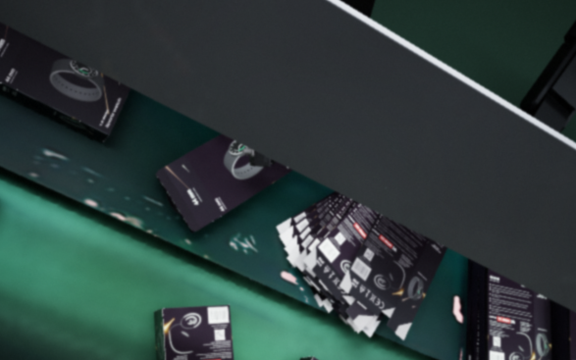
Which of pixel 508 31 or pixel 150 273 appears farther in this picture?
pixel 508 31

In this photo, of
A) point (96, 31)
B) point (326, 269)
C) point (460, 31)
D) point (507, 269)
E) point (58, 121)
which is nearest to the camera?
point (96, 31)

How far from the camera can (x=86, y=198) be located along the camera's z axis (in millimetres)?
1005

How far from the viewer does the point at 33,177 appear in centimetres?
98.0

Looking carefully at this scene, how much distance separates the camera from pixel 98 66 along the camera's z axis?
0.641m

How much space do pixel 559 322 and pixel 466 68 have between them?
138.6cm

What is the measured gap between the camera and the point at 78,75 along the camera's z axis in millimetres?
1000

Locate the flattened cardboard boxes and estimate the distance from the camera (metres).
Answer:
(335, 267), 1.113 metres

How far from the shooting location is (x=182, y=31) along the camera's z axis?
55.8cm

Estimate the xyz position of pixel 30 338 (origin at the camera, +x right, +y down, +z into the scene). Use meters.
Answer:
(-0.337, 0.209, 0.969)

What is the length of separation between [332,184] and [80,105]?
1.414 feet

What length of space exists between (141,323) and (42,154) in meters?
0.271

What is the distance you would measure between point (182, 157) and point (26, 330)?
1.011 ft

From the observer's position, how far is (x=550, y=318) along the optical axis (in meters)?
1.280

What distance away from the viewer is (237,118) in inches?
25.76

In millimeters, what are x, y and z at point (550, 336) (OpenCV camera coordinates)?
(445, 266, 1261)

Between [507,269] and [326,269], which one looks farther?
[326,269]

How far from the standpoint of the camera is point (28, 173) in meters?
0.978
